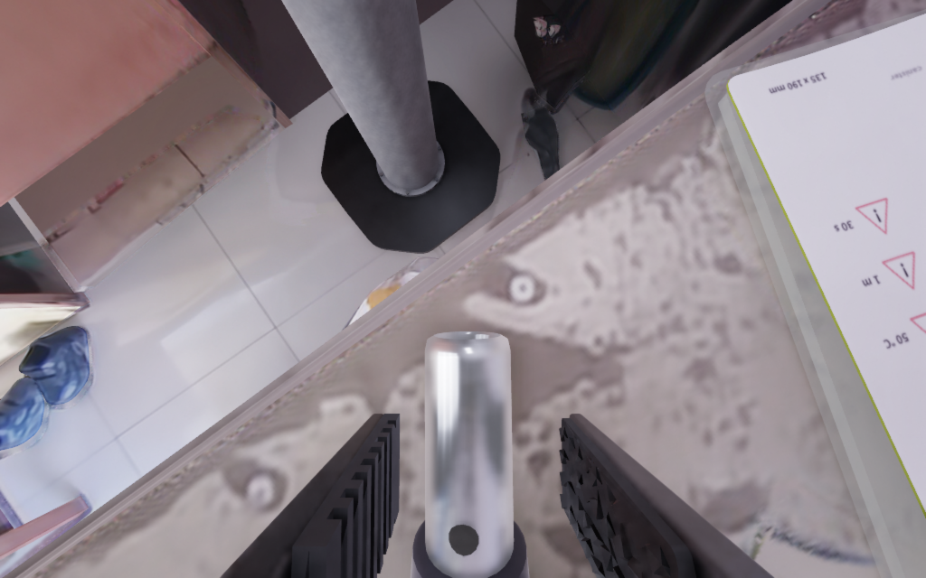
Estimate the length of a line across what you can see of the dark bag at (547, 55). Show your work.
Physical size ~ 29.9 cm
Endpoints: (515, 13), (571, 86)
Apparent size = sqrt((571 - 515)**2 + (86 - 13)**2) = 92 px
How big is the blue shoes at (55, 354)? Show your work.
Physical size ~ 19.5 cm
Endpoints: (40, 336), (83, 386)
Apparent size = sqrt((83 - 40)**2 + (386 - 336)**2) = 66 px
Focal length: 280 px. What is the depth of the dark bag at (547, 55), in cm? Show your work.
Distance from the camera = focal length * physical size / apparent size = 280 * 29.9 / 92 = 91.0 cm
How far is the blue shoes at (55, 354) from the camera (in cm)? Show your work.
Distance from the camera = focal length * physical size / apparent size = 280 * 19.5 / 66 = 82.7 cm
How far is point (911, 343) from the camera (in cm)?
7.8
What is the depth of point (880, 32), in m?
0.09
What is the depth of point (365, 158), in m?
0.88
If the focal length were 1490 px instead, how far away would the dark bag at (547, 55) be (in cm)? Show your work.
Distance from the camera = focal length * physical size / apparent size = 1490 * 29.9 / 92 = 484.2 cm
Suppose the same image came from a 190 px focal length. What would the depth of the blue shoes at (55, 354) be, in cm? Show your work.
Distance from the camera = focal length * physical size / apparent size = 190 * 19.5 / 66 = 56.1 cm
